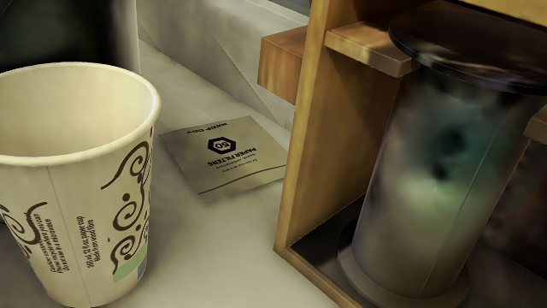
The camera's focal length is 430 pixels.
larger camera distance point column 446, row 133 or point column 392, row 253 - point column 392, row 253
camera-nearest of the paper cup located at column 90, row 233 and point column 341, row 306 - the paper cup located at column 90, row 233
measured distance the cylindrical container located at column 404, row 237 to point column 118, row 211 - 14.5 cm
